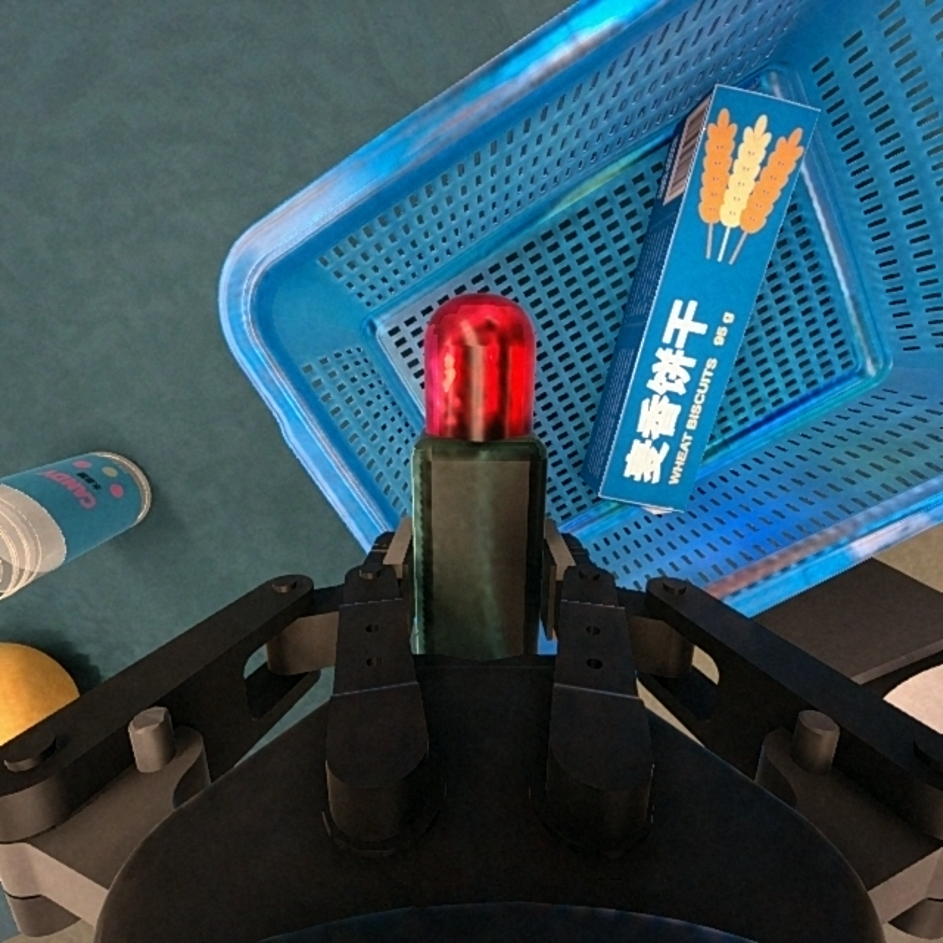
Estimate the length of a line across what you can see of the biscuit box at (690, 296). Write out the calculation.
Real size ≈ 6.7 cm
Opposite edges: (633, 277), (749, 317)
Size in the image = √((749 - 633)² + (317 - 277)²) = 123 px
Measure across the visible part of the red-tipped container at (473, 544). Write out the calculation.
Real size ≈ 3.5 cm
Opposite edges: (414, 542), (543, 548)
Size in the image = √((543 - 414)² + (548 - 542)²) = 129 px
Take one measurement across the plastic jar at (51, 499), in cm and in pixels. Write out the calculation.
Real size ≈ 5.2 cm
Opposite edges: (34, 468), (81, 553)
Size in the image = √((81 - 34)² + (553 - 468)²) = 97 px
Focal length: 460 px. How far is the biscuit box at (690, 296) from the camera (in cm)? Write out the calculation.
Depth = focal length · real size / size in the image = 460 · 6.7 / 123 = 25.1 cm
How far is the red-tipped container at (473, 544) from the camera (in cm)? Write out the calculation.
Depth = focal length · real size / size in the image = 460 · 3.5 / 129 = 12.5 cm
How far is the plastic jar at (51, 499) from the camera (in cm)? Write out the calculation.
Depth = focal length · real size / size in the image = 460 · 5.2 / 97 = 24.7 cm
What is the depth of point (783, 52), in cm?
24.0
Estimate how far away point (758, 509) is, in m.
0.257
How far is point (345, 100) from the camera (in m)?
0.256
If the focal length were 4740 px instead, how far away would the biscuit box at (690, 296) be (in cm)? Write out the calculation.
Depth = focal length · real size / size in the image = 4740 · 6.7 / 123 = 258.2 cm
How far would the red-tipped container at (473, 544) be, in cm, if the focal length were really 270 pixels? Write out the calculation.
Depth = focal length · real size / size in the image = 270 · 3.5 / 129 = 7.3 cm
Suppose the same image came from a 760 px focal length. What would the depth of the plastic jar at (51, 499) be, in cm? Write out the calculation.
Depth = focal length · real size / size in the image = 760 · 5.2 / 97 = 40.7 cm
